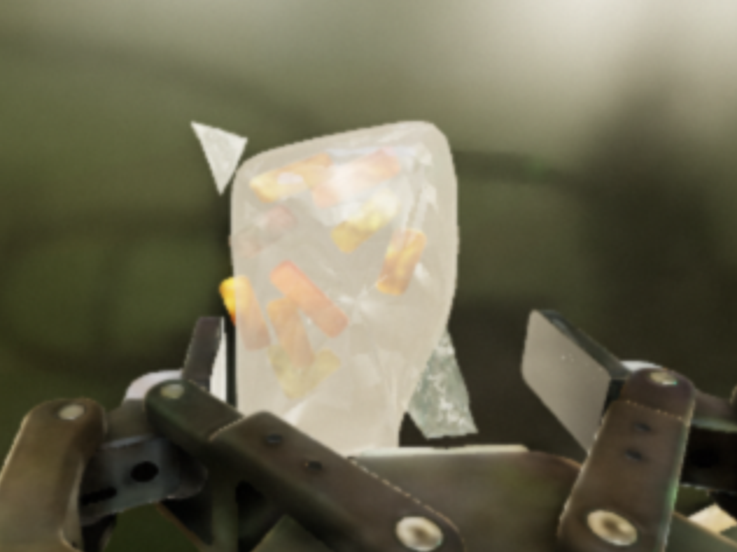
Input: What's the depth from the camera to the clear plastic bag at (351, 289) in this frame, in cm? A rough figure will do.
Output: 20 cm.
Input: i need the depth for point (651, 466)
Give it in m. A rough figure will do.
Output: Estimated at 0.09 m.
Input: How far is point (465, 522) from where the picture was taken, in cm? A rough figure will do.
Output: It's about 9 cm away.
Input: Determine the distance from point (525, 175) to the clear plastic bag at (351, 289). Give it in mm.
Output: 84 mm
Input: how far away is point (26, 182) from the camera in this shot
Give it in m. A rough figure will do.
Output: Around 0.19 m.
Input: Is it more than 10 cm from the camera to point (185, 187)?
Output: Yes.
